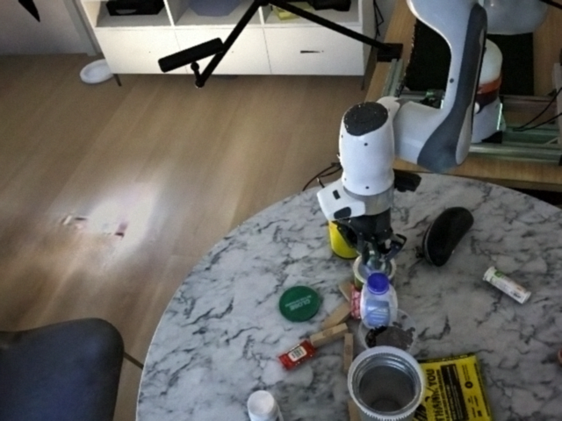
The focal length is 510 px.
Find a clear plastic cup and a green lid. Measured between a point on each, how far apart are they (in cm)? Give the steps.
Clear plastic cup: pixel (404, 335), depth ≈ 86.3 cm
Green lid: pixel (300, 296), depth ≈ 108.5 cm
Offset in the image plane ≈ 16.9 cm
Depth offset = 108.5 - 86.3 = 22.2 cm
Straight-line distance = √(offset in the image plane² + depth offset²) = √(16.9² + 22.2²) = 27.9 cm
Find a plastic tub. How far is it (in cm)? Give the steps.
Position in the image: (371, 416)
Edge pixels: (347, 383), (425, 383)
Apparent span = 425 - 347 = 78 px
Actual span ≈ 11.7 cm
Distance from the camera = focal length · actual span / apparent span = 510 · 11.7 / 78 = 76.5 cm
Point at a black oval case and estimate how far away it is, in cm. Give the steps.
Position in the image: (435, 254)
Edge pixels: (429, 225), (457, 244)
Apparent span = √((457 - 429)² + (244 - 225)²) = 34 px
Actual span ≈ 7.0 cm
Distance from the camera = focal length · actual span / apparent span = 510 · 7.0 / 34 = 105.0 cm
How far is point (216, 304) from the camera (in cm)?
111.1
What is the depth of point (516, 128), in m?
1.319
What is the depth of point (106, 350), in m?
1.409
